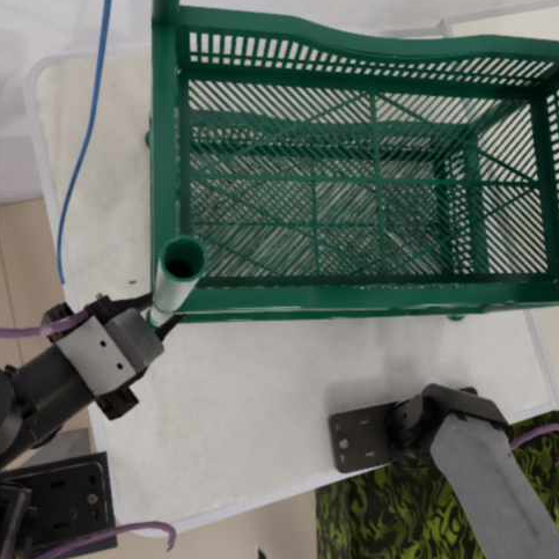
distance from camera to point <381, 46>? roughly 51.9 centimeters
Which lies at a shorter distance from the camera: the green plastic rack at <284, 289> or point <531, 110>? the green plastic rack at <284, 289>
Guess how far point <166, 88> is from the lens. roughly 45.0 centimeters
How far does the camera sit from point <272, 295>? roughly 44.9 centimeters
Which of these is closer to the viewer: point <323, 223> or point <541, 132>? point <541, 132>
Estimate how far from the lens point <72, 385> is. roughly 46.5 centimeters
